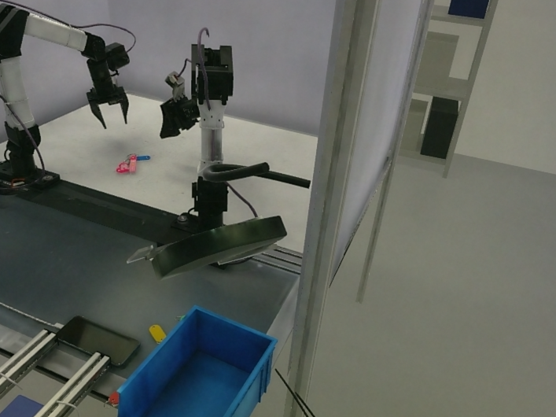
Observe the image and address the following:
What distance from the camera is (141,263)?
1.134 metres

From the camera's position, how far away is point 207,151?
1121 mm

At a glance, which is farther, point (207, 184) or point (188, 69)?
point (188, 69)

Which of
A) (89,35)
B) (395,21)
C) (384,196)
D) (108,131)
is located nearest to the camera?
(395,21)

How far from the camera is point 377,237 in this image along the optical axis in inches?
78.71

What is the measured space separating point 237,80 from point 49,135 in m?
0.714

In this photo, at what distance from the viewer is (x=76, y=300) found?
1015 millimetres

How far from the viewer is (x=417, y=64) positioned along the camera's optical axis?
1.629 metres

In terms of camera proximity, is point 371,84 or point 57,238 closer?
point 371,84

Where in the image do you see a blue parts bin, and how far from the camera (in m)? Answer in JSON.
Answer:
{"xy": [201, 348], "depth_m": 0.919}

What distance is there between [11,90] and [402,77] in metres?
1.151

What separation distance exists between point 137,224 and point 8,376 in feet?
1.694

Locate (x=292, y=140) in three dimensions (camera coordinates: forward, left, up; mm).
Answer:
(1790, -55, 250)

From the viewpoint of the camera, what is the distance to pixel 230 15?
1.784 meters

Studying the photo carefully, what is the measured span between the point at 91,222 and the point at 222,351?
571 mm

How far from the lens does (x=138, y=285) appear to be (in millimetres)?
1068

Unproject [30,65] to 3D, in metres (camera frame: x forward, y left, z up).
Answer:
(1.684, 0.863, 0.497)

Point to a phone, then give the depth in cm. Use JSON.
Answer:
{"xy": [122, 344], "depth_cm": 91.6}

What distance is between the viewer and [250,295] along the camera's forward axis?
42.15 inches
